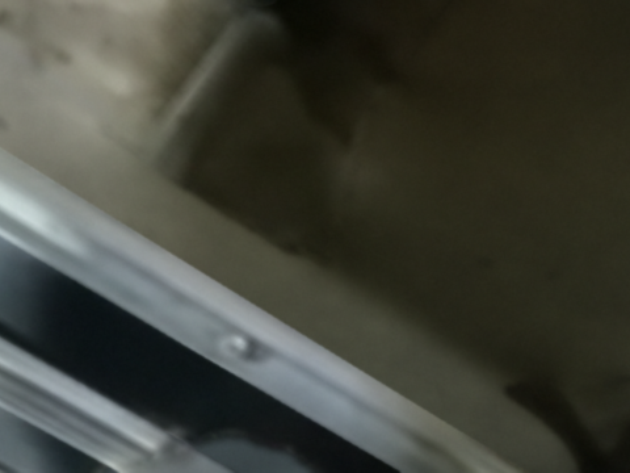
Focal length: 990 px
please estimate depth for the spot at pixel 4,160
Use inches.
Close to 8.3 inches.
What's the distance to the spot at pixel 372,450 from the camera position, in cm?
I'd estimate 24.2 centimetres.
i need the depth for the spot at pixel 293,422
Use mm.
249 millimetres.
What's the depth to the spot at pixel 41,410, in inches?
9.8 inches or so.
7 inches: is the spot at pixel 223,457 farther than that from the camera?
yes
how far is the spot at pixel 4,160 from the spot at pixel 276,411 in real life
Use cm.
Best guess: 9.0 centimetres.
